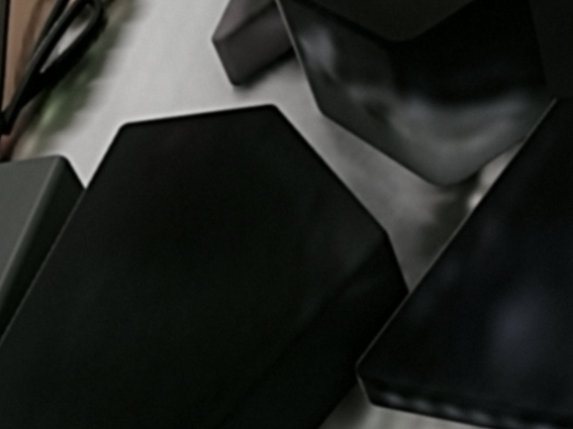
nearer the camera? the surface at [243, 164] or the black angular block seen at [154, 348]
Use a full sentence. Checking the surface at [243, 164] against the black angular block seen at [154, 348], the one with less depth is the black angular block seen at [154, 348].
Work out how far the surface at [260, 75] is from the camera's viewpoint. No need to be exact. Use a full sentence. From the look of it, the surface at [260, 75] is 48 cm from the camera.
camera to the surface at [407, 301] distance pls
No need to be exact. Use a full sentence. The depth of the surface at [407, 301] is 34 cm.
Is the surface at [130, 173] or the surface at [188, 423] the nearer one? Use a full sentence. For the surface at [130, 173] versus the surface at [188, 423], closer to the camera is the surface at [188, 423].
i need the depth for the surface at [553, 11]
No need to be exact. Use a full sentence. From the look of it, the surface at [553, 11] is 28 cm from the camera.
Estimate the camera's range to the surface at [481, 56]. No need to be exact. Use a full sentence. The camera is separated from the surface at [481, 56] by 37 cm.
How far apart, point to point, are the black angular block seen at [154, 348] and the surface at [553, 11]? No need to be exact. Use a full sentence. The actual distance between the black angular block seen at [154, 348] and the surface at [553, 11] is close to 14 cm.
